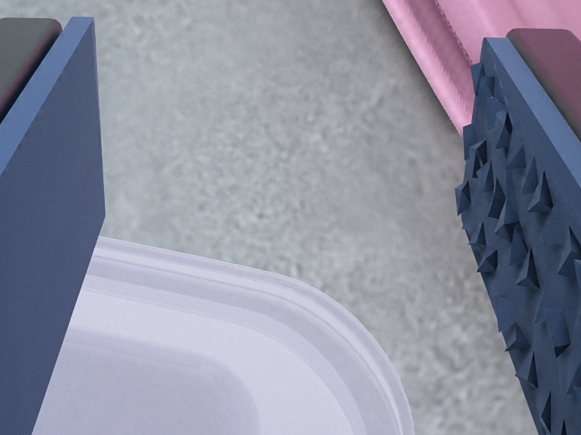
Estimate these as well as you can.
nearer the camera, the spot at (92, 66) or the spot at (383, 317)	the spot at (92, 66)
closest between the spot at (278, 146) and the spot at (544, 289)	the spot at (544, 289)
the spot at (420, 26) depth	154 mm
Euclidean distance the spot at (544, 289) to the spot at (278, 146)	107 mm
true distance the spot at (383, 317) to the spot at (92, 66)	93 mm
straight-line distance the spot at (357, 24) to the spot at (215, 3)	25 mm
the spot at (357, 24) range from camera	168 mm
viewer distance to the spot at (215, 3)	170 mm
